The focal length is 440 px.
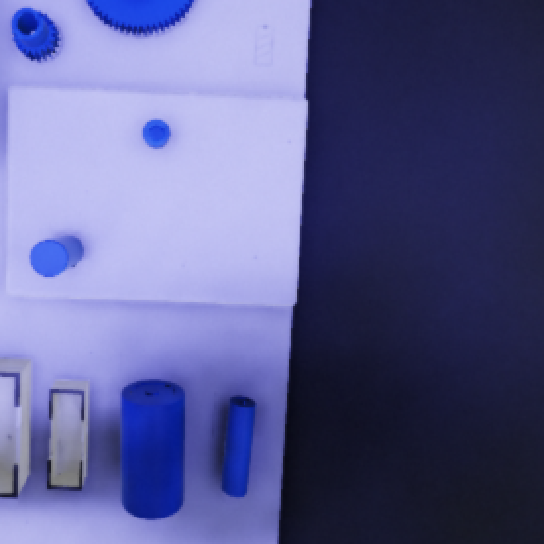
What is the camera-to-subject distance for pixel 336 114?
25.0 cm

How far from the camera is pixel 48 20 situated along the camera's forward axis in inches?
7.38

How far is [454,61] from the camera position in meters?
0.263

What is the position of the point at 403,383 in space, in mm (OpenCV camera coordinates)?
(64, 61, 282)

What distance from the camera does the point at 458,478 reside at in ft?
0.981

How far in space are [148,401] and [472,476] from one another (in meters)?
0.198

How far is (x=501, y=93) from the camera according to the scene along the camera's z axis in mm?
273

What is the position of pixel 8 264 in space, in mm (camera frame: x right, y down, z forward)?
(-136, -4, 196)

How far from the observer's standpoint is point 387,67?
0.254 metres

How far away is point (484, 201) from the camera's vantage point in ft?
0.915

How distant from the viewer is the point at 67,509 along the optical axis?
0.235m

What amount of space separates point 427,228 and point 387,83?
3.25 inches

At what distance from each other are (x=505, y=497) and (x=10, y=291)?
0.304m

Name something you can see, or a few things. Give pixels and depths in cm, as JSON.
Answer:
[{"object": "large blue cylinder", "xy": [142, 448], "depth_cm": 20.8}, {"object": "thin blue rod", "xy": [232, 454], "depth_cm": 24.1}, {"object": "blue peg", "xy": [59, 248], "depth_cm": 16.9}]
